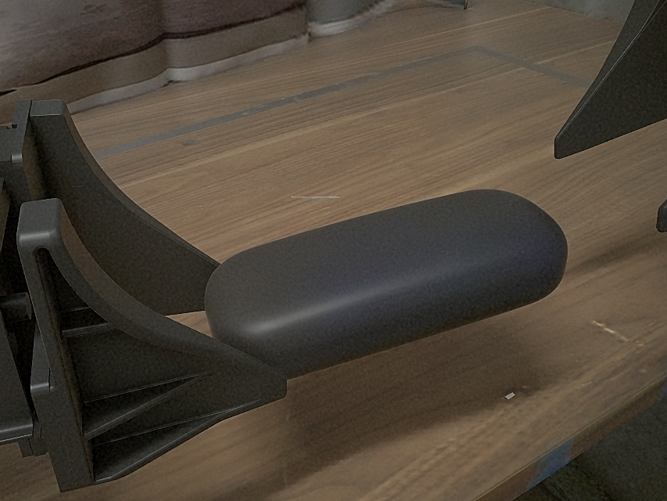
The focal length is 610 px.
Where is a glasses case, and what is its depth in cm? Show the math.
Location: (294, 300)
Edges: (210, 331), (559, 226)
Apparent size = √((559 - 210)² + (331 - 226)²) = 364 px
Physical size ≈ 15.5 cm
Depth = focal length × physical size / apparent size = 610 × 15.5 / 364 = 26.0 cm
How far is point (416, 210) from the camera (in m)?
0.281
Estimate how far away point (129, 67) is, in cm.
69.1
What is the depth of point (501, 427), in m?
0.308
